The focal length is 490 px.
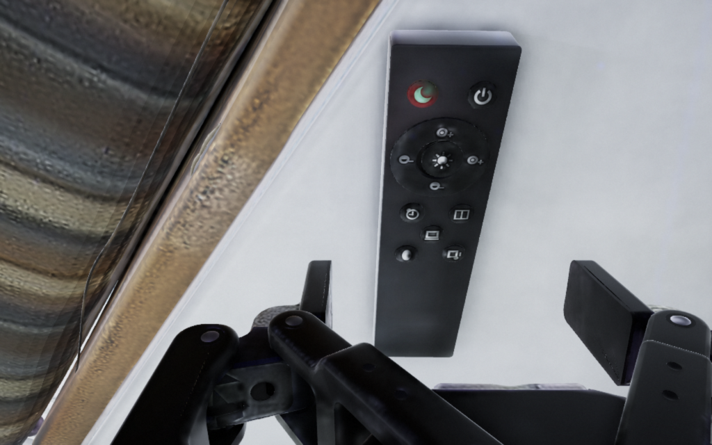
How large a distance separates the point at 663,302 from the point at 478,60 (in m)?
0.168

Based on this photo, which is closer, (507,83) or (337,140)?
(507,83)

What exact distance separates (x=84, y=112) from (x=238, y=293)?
11.1 cm

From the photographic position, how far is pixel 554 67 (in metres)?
0.163

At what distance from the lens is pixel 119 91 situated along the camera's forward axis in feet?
0.735

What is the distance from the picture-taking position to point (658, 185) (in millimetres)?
193

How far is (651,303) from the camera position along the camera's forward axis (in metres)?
0.237

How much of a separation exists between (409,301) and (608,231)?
89 millimetres

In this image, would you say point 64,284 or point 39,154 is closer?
point 39,154

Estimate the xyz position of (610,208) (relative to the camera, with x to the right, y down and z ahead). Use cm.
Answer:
(10.4, -0.6, 20.0)

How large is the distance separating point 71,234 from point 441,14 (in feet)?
0.775

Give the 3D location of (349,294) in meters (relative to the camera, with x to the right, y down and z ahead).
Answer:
(-0.003, 0.034, 0.232)

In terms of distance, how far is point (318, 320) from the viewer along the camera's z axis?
11.5 centimetres

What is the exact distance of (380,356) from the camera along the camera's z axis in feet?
0.308

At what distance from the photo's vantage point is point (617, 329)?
0.428ft

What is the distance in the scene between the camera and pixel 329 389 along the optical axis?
0.092 metres

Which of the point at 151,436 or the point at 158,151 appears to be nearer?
the point at 151,436

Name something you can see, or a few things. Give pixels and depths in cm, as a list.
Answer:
- black remote control [430,182]: 17.1 cm
